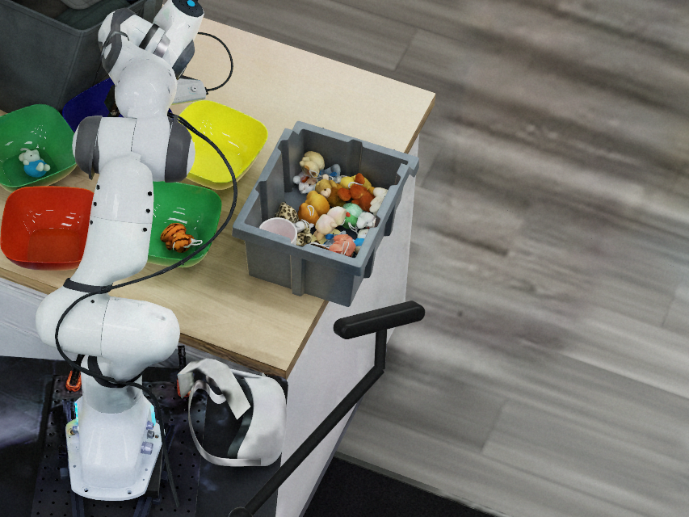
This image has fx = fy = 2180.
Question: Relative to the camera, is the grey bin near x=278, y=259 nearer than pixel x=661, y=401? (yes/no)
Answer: yes

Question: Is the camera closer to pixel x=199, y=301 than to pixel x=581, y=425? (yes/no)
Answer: yes

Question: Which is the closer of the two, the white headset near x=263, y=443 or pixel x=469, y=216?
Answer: The white headset near x=263, y=443 is closest.

